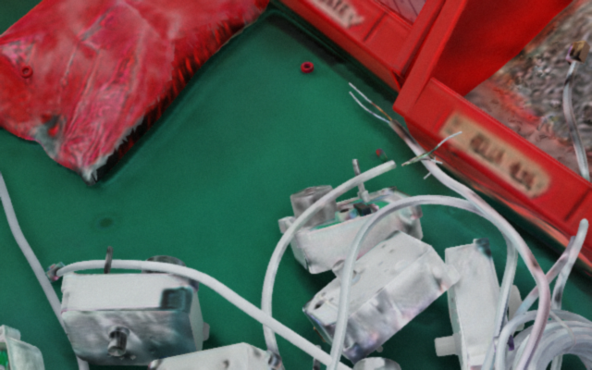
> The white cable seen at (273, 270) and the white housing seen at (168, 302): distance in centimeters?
Around 5.7 cm.
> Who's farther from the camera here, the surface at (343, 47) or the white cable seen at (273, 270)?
I'd go with the surface at (343, 47).
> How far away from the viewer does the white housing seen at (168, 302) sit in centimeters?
Close to 68.3 cm.
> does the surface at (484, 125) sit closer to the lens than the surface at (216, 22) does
Yep.
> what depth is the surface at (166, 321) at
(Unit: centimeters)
Close to 68.9 cm.
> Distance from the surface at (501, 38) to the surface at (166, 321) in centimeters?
My estimate is 25.8 cm.
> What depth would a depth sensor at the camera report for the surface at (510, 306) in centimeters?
Somewhere near 70.3 cm.
